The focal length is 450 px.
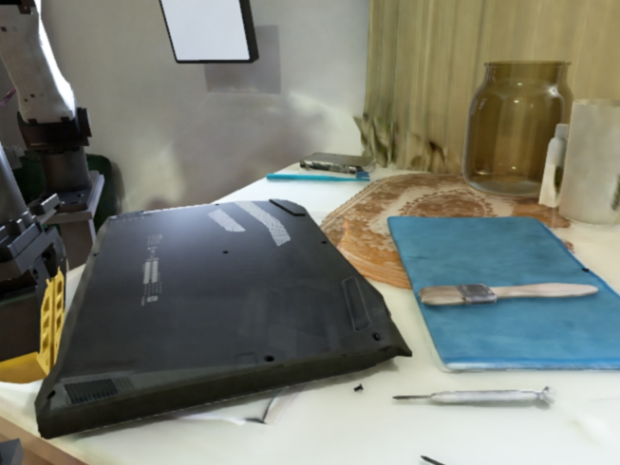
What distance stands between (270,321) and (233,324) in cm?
2.8

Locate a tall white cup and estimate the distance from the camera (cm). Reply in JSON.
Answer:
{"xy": [596, 175], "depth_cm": 56.4}

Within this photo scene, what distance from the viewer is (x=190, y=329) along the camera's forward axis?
1.102 ft

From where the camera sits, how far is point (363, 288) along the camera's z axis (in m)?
0.393

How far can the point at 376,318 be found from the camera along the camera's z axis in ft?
1.146

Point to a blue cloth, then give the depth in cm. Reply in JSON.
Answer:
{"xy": [571, 329], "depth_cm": 36.8}

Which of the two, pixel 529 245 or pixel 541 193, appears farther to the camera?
pixel 541 193

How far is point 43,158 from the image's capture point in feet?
2.115

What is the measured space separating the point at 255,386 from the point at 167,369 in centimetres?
5.9

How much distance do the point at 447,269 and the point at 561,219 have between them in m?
0.246

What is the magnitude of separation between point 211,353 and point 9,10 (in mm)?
395

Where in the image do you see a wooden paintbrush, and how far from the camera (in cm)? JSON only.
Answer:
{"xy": [558, 291], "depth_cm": 41.0}

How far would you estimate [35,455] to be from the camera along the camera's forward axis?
1.309ft

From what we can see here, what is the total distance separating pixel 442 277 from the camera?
1.476 ft

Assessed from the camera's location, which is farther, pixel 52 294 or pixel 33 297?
pixel 52 294

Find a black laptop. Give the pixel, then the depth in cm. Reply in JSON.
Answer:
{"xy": [180, 344], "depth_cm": 31.8}

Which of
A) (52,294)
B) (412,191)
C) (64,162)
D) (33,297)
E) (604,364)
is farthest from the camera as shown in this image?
(412,191)

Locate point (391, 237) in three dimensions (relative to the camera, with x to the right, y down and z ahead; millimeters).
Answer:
(99, 6, 554)

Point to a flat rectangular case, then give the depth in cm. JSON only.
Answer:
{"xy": [344, 163], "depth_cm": 83.3}

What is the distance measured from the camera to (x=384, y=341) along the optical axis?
328 mm

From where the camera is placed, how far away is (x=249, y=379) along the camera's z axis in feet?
0.973

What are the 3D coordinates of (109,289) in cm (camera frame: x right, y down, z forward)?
(-17.6, 5.1, 39.4)
